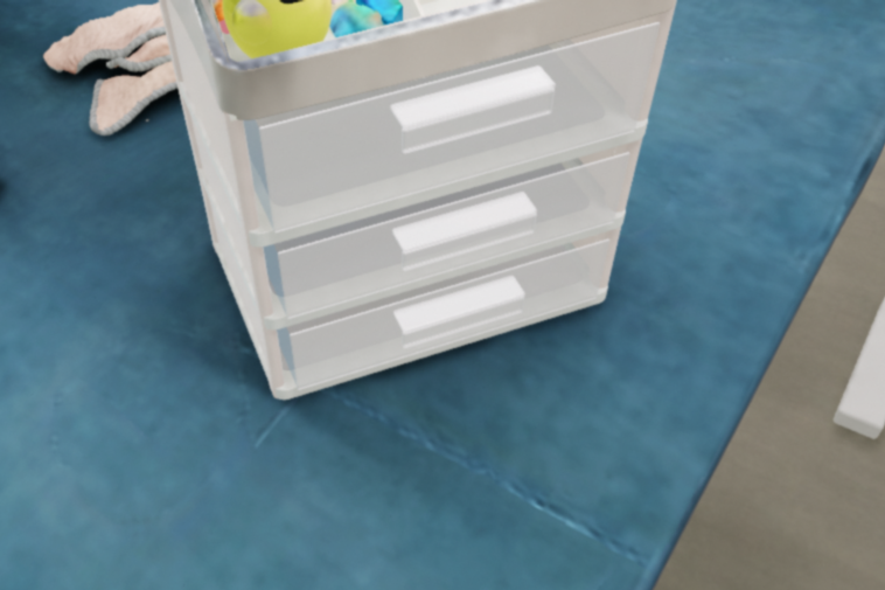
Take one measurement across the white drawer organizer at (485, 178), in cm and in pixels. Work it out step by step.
Real span ≈ 23.2 cm
Edges: (203, 199), (627, 199)
Span in pixels = 627 - 203 = 424 px
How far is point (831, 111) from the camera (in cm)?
68.6
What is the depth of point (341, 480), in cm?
51.8
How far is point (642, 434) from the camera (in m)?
0.526
